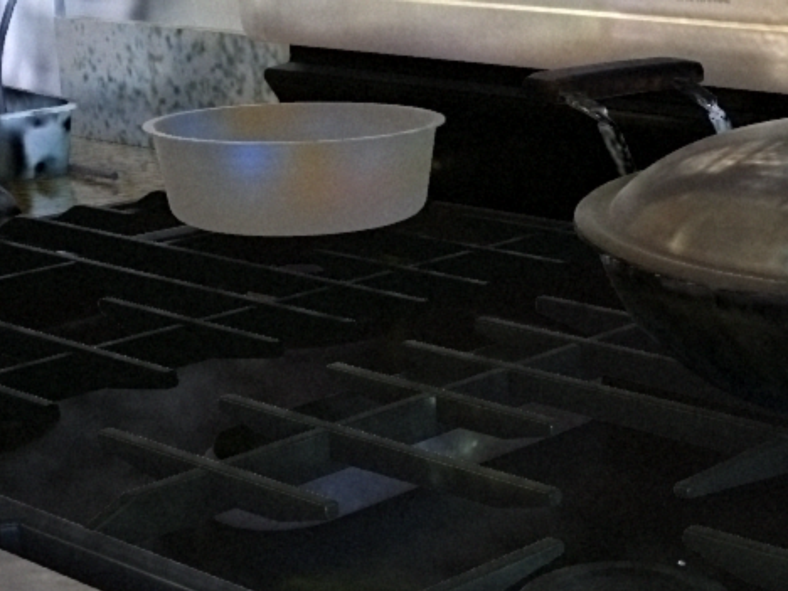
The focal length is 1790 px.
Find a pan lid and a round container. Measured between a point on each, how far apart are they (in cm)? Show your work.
Pan lid: pixel (734, 206), depth ~ 64.4 cm
Round container: pixel (285, 165), depth ~ 94.9 cm
Difference across the image ~ 21.9 cm
Depth difference = 94.9 - 64.4 = 30.5 cm
Total distance = sqrt(difference across the image**2 + depth difference**2) = sqrt(21.9**2 + 30.5**2) = 37.5 cm
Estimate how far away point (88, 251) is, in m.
1.000
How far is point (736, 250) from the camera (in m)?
0.629
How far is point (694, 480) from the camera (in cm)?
62.2
